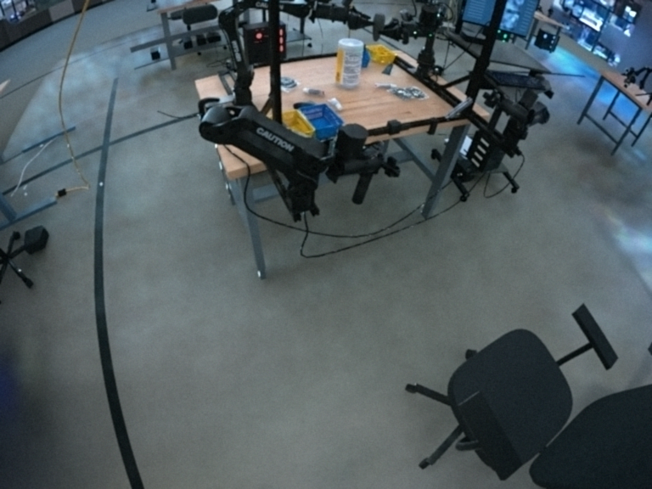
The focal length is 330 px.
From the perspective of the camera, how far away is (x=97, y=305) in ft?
5.038

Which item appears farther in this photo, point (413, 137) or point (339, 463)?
point (413, 137)

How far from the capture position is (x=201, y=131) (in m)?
0.653

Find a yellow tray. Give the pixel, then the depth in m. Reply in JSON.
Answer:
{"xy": [379, 52], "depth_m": 1.631}

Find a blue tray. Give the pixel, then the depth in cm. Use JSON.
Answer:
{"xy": [320, 122], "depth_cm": 116.6}

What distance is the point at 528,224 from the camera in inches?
81.39

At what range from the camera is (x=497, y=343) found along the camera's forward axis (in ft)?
3.475

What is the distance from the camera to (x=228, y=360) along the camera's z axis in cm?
144.6

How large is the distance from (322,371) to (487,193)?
1734 millimetres

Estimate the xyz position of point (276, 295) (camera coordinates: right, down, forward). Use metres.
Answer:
(-0.256, 0.265, 1.663)

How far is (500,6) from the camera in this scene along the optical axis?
2.854 feet

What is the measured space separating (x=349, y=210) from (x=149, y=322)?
4.396 ft

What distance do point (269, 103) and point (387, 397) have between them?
1308 mm

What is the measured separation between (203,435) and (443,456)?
1092mm

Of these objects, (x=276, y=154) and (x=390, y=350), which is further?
(x=390, y=350)

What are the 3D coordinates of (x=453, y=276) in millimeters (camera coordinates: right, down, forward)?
(736, 183, 1785)

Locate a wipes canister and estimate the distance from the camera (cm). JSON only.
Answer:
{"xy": [352, 57], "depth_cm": 122.1}

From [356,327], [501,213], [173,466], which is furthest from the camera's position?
[501,213]

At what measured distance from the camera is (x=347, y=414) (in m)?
1.331

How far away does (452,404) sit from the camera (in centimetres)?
95.5
